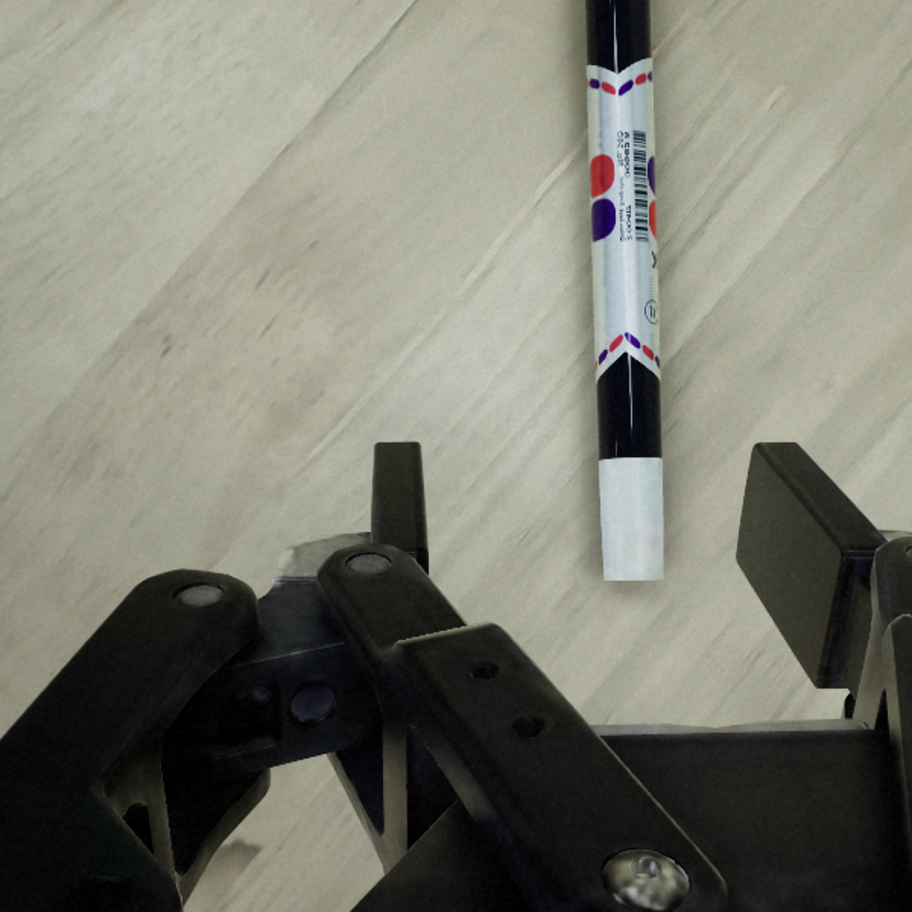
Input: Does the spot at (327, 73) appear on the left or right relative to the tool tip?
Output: left
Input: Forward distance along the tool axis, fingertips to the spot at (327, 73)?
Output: 0.122m
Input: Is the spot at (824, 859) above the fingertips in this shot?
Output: no
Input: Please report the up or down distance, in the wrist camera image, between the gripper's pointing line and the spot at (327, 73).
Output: up by 0.054m
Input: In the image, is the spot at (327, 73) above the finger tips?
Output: yes
